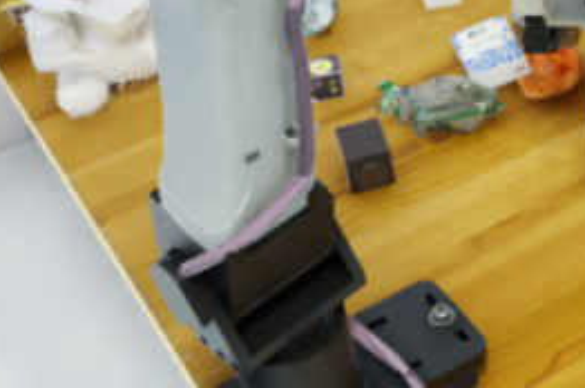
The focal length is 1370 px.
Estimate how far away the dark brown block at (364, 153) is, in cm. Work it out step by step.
Physical size ≈ 4.9 cm
Endpoints: (356, 122), (374, 189)
Size in pixels = √((374 − 356)² + (189 − 122)²) = 69 px
Distance from the camera = focal length × physical size / size in pixels = 1370 × 4.9 / 69 = 97.3 cm
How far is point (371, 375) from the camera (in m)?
0.751
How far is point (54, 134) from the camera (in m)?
0.998
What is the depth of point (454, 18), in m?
1.074
